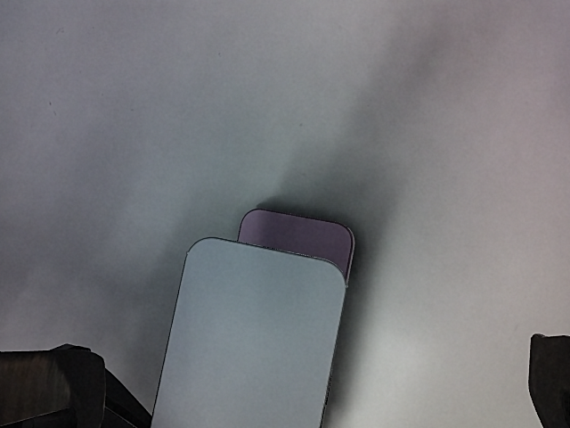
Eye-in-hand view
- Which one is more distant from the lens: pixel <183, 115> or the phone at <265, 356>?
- Pixel <183, 115>
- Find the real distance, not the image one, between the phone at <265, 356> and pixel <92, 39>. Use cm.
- 28.4 cm
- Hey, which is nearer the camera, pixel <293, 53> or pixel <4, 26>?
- Pixel <293, 53>
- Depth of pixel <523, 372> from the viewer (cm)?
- 24.3 cm
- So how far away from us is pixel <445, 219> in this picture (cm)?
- 26.1 cm
